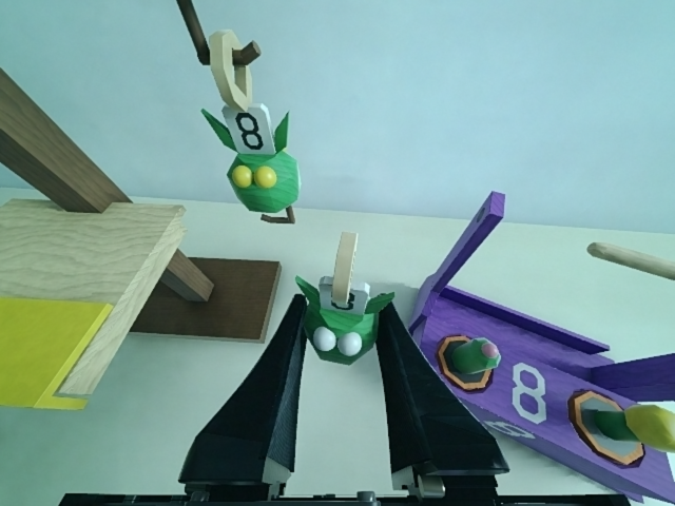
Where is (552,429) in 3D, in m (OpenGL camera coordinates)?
(0.158, -0.130, -0.166)

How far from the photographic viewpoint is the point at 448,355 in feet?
0.635

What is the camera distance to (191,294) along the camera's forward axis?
0.250 m

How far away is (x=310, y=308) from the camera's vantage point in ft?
0.364

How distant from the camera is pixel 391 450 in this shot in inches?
3.66

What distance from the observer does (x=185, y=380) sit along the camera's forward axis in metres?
0.234

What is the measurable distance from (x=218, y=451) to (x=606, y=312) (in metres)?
0.417

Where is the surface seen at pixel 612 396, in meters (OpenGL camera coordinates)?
(0.217, -0.114, -0.178)

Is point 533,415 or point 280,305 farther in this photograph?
point 280,305

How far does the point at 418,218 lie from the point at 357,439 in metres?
0.298

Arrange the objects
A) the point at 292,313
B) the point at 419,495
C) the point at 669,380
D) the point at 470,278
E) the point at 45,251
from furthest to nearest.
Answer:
the point at 470,278 → the point at 669,380 → the point at 45,251 → the point at 292,313 → the point at 419,495

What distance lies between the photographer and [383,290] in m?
0.291

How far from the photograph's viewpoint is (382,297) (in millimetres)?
91

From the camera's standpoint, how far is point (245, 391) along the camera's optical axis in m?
0.077

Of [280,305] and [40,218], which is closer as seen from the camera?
[40,218]

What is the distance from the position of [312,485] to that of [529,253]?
38.0 centimetres

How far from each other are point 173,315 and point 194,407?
9.8 centimetres
